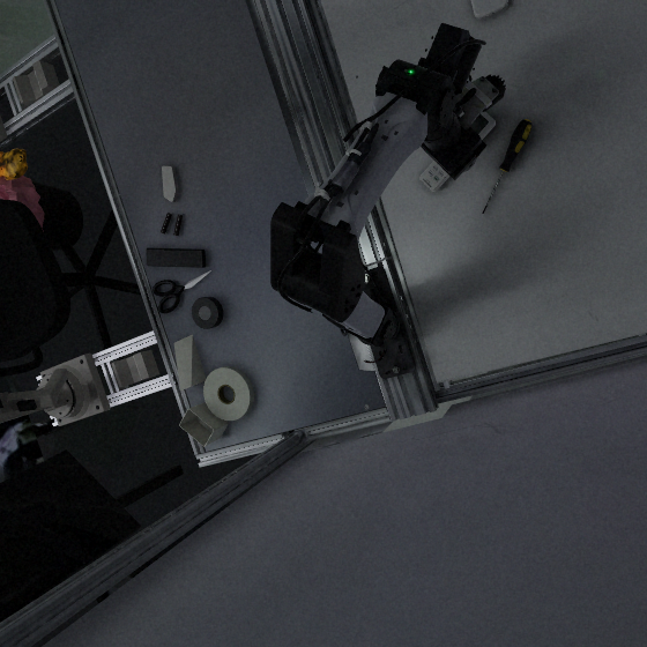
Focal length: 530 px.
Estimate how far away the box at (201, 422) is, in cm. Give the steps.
Actual size ≈ 8.9 cm
Edges: (187, 410), (219, 437)
Size in pixels = √((219 - 187)² + (437 - 410)²) = 42 px
Distance = focal length × actual size / size in pixels = 530 × 8.9 / 42 = 112.3 cm
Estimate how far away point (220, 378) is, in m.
1.11
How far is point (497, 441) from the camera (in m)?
0.70
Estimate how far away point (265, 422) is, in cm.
110.7
